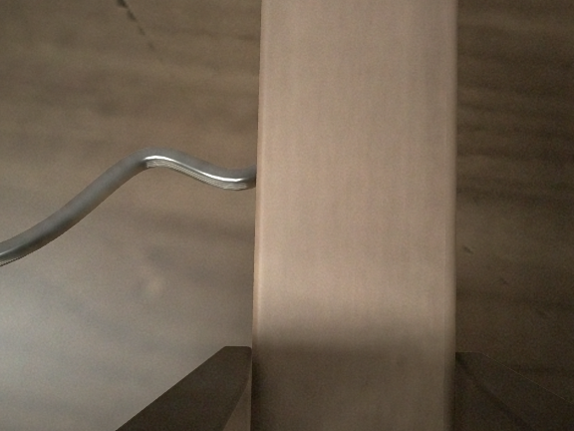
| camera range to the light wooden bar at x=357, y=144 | 10.7 cm |
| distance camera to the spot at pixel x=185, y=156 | 11.4 cm |
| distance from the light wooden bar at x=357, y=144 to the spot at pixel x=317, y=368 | 3.1 cm |
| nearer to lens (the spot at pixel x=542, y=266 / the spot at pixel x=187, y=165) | the spot at pixel x=187, y=165 |
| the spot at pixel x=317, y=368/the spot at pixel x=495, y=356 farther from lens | the spot at pixel x=495, y=356 |
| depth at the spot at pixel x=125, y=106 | 19.2 cm |
